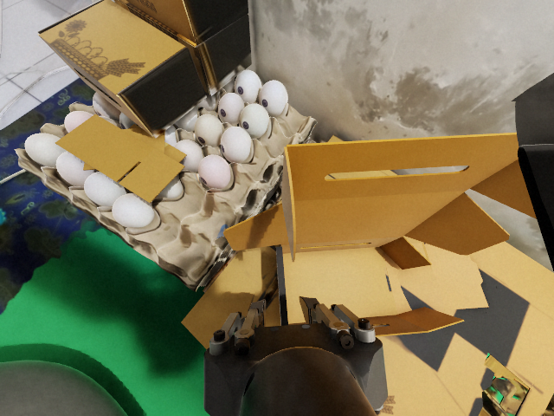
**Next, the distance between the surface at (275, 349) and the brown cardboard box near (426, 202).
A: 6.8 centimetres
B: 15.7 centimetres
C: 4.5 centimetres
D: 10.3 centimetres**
B

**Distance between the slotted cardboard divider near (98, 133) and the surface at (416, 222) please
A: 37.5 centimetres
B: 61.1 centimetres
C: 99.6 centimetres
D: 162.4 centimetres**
A

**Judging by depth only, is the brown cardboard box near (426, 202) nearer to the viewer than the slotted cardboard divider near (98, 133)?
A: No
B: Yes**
B

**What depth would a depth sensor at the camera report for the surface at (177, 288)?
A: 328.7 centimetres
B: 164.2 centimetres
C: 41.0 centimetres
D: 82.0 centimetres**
C

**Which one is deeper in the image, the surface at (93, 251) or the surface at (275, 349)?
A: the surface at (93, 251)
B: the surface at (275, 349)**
A

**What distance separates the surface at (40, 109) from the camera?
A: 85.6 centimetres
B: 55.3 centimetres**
B

